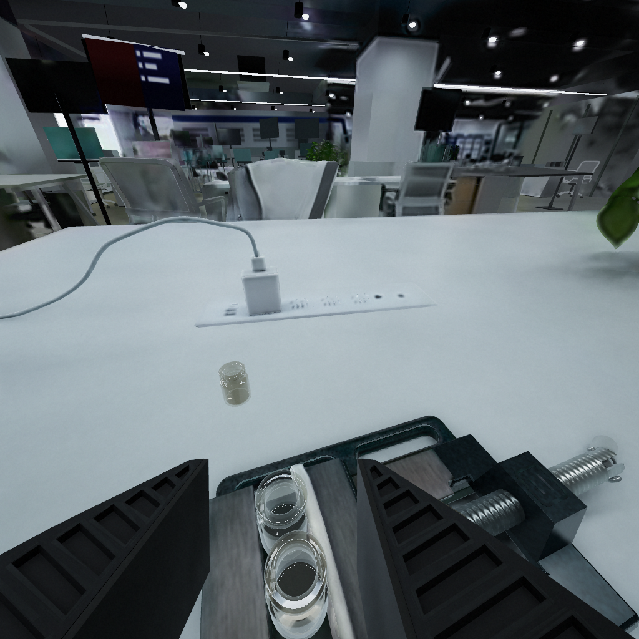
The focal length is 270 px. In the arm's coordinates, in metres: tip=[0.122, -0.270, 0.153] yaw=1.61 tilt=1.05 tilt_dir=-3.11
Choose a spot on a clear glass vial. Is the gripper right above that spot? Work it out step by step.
Clear glass vial: pixel (297, 576)
Where the gripper would land: (294, 600)
Gap right in the image ~ 0.000 m
Gap up in the image ~ 0.006 m
Image right, in the arm's axes = (cos(yaw), sin(yaw)) = (cos(1.61), sin(1.61)) = (-0.039, 0.999)
Image up, in the arm's axes = (-sin(yaw), cos(yaw)) = (-0.999, -0.039)
Move = gap right * image right + gap up * image up = 0.000 * (-0.039, 0.999) + 0.006 * (-0.999, -0.039) = (-0.006, 0.000) m
Target = tip + move = (0.122, -0.270) + (-0.006, 0.000) = (0.116, -0.270) m
Length of the move = sqrt((-0.006)**2 + 0.000**2) = 0.006 m
Lined up (within 0.02 m)? 0.006 < 0.02, so yes
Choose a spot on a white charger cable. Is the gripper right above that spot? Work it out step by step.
White charger cable: pixel (261, 263)
Where the gripper would land: (294, 600)
Gap right in the image ~ -0.057 m
Gap up in the image ~ 0.259 m
Image right, in the arm's axes = (cos(yaw), sin(yaw)) = (cos(1.61), sin(1.61)) = (-0.039, 0.999)
Image up, in the arm's axes = (-sin(yaw), cos(yaw)) = (-0.999, -0.039)
Move = gap right * image right + gap up * image up = -0.057 * (-0.039, 0.999) + 0.259 * (-0.999, -0.039) = (-0.257, -0.067) m
Target = tip + move = (0.122, -0.270) + (-0.257, -0.067) = (-0.135, -0.337) m
Length of the move = sqrt((-0.257)**2 + (-0.067)**2) = 0.266 m
Lined up (within 0.02 m)? 0.266 >= 0.02, so no
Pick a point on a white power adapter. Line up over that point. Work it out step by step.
White power adapter: pixel (269, 301)
Where the gripper would land: (294, 600)
Gap right in the image ~ -0.050 m
Gap up in the image ~ 0.252 m
Image right, in the arm's axes = (cos(yaw), sin(yaw)) = (cos(1.61), sin(1.61)) = (-0.039, 0.999)
Image up, in the arm's axes = (-sin(yaw), cos(yaw)) = (-0.999, -0.039)
Move = gap right * image right + gap up * image up = -0.050 * (-0.039, 0.999) + 0.252 * (-0.999, -0.039) = (-0.250, -0.060) m
Target = tip + move = (0.122, -0.270) + (-0.250, -0.060) = (-0.128, -0.330) m
Length of the move = sqrt((-0.250)**2 + (-0.060)**2) = 0.257 m
Lined up before moving (within 0.02 m)? 0.257 >= 0.02, so no
